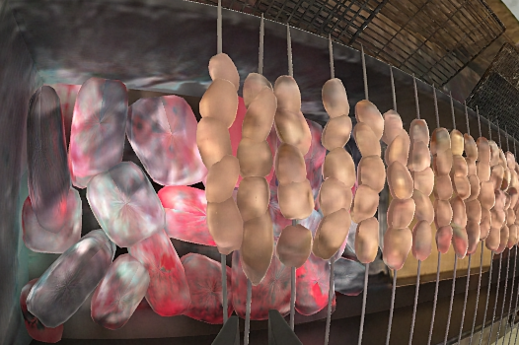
the meat skewer at pixel (225, 237) depth along approach from fingertips = 19 millimetres
the meat skewer at pixel (225, 237) left or right of hand = left
EE-frame delta to the charcoal ember at pixel (99, 127) = left 85 millimetres, then up 59 millimetres, then forward 81 millimetres
lens-to-point at (150, 14) distance = 121 millimetres
the point at (413, 149) fingertip range = 137 millimetres
the point at (150, 14) left-right relation to gripper = left
the point at (333, 187) approach depth from the gripper tips = 46 millimetres
